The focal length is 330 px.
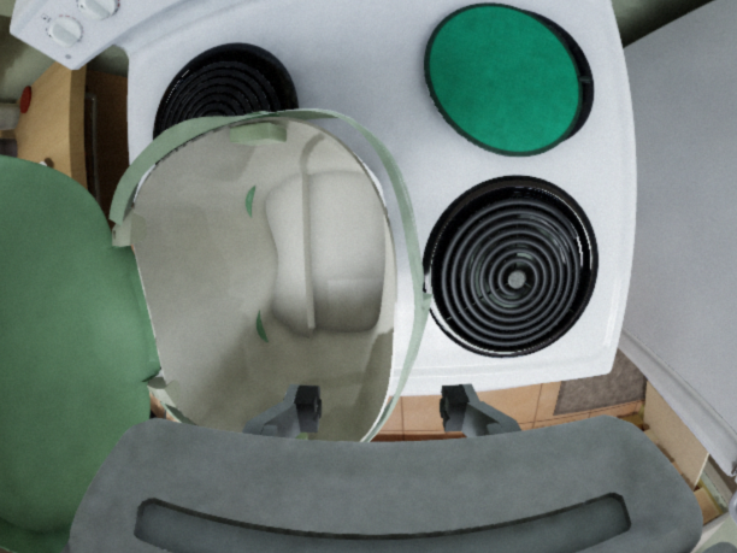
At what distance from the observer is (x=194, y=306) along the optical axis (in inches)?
9.86

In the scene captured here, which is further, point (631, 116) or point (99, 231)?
point (631, 116)

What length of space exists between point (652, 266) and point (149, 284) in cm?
83.3

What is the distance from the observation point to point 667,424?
3.304 ft

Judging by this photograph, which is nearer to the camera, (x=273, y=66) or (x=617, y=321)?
(x=273, y=66)

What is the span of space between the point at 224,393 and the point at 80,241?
0.193 meters

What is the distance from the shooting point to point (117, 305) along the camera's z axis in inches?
7.64

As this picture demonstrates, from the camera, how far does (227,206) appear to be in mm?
296

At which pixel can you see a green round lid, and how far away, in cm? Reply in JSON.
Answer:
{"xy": [483, 53], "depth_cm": 28.8}

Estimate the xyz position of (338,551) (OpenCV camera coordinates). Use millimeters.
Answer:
(-8, 69, 61)

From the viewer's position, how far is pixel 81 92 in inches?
16.41

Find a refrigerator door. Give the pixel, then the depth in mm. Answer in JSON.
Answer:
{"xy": [681, 400], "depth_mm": 388}

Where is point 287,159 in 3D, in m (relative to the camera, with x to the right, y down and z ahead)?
(-0.077, -0.110, 0.286)

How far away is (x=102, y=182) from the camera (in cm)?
58.5

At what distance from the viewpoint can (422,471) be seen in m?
0.085

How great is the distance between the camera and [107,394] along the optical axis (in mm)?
191

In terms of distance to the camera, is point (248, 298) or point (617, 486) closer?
point (617, 486)

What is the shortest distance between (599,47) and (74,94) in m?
0.930

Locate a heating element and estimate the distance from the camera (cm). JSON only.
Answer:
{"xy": [519, 276], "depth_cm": 37.4}
